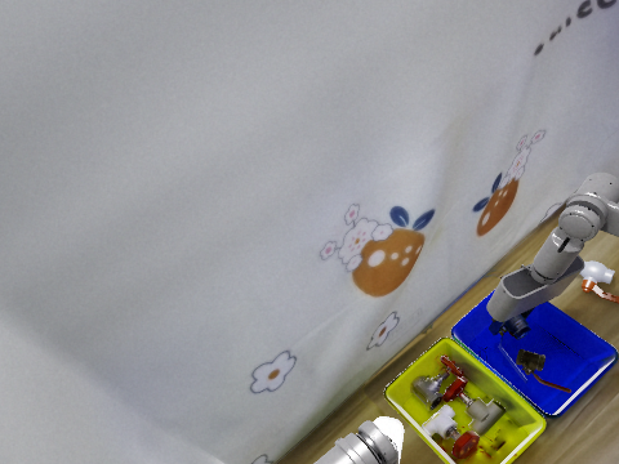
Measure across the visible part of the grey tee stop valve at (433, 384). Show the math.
True span ≈ 10.1 cm
Edges: (419, 399), (455, 363)
Span in pixels = √((455 − 419)² + (399 − 363)²) = 51 px
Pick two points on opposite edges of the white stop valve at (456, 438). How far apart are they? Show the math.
True span ≈ 9.6 cm
Edges: (433, 415), (471, 453)
Span in pixels = √((471 − 433)² + (453 − 415)²) = 54 px
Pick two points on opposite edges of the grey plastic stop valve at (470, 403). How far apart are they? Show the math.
True span ≈ 10.6 cm
Edges: (450, 384), (493, 424)
Span in pixels = √((493 − 450)² + (424 − 384)²) = 59 px
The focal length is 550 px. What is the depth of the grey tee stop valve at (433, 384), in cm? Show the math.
Distance = focal length × true span / span in pixels = 550 × 10.1 / 51 = 108.9 cm
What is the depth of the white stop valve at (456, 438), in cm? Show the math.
Distance = focal length × true span / span in pixels = 550 × 9.6 / 54 = 97.8 cm
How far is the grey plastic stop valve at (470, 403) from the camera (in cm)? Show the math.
Distance = focal length × true span / span in pixels = 550 × 10.6 / 59 = 98.8 cm
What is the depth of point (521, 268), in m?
0.934
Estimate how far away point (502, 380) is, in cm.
101.1
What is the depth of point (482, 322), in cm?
114.4
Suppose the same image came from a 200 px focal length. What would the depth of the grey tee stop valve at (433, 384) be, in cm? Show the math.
Distance = focal length × true span / span in pixels = 200 × 10.1 / 51 = 39.6 cm
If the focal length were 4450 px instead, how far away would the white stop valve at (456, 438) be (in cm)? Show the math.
Distance = focal length × true span / span in pixels = 4450 × 9.6 / 54 = 791.1 cm
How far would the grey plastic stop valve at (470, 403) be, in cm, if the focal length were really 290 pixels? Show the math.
Distance = focal length × true span / span in pixels = 290 × 10.6 / 59 = 52.1 cm
